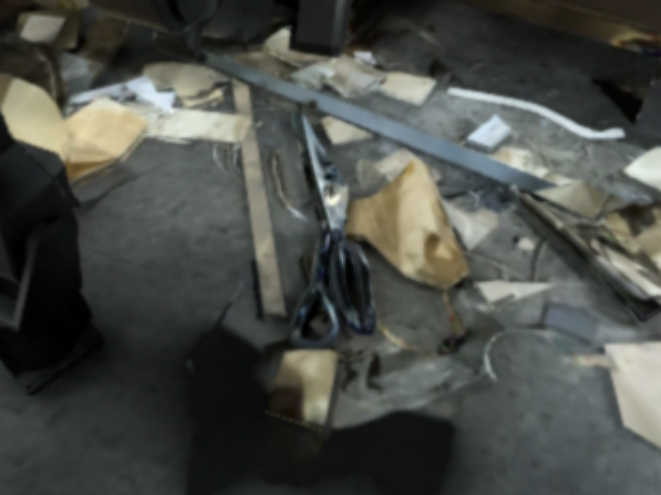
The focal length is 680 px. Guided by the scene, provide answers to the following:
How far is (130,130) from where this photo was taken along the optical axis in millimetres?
650

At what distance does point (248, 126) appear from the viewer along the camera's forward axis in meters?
0.651

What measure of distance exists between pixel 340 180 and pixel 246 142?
10.5 cm

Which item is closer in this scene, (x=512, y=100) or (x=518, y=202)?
(x=518, y=202)

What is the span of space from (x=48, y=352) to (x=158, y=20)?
0.235 metres

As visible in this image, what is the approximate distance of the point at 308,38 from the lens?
2.006 ft

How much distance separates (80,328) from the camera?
490 mm

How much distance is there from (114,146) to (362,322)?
0.302m

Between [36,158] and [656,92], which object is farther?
[656,92]

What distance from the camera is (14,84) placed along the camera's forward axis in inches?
25.68

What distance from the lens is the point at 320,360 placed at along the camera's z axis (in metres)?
0.475

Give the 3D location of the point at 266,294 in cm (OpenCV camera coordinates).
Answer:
(-4.9, 3.6, 52.1)

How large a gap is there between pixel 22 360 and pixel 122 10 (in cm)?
24.6

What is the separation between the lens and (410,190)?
569 mm

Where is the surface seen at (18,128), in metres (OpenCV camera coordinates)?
(-0.283, -0.107, 0.630)

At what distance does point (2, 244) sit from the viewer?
0.387m

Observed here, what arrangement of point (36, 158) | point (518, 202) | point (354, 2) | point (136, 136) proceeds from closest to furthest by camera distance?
point (36, 158) < point (518, 202) < point (136, 136) < point (354, 2)
